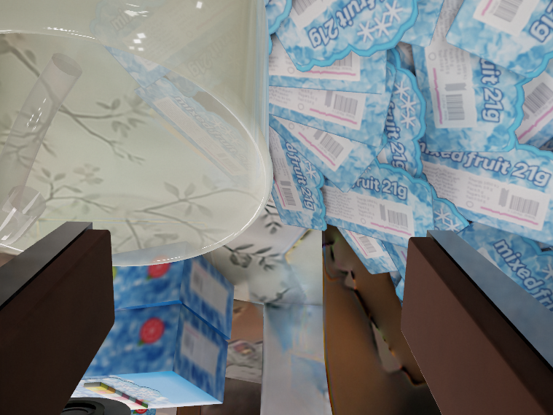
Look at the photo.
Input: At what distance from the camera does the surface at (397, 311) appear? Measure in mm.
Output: 562 mm
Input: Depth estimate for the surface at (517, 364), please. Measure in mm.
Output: 47 mm
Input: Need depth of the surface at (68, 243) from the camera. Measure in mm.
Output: 73 mm
